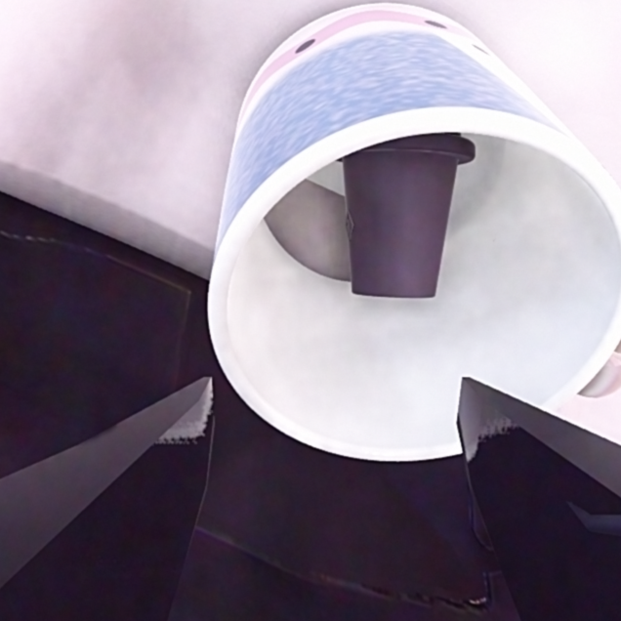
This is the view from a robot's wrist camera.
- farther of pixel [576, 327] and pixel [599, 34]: pixel [599, 34]
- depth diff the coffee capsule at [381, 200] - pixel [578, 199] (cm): 2.3
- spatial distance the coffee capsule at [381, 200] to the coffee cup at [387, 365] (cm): 4.2
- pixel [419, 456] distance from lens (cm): 16.5
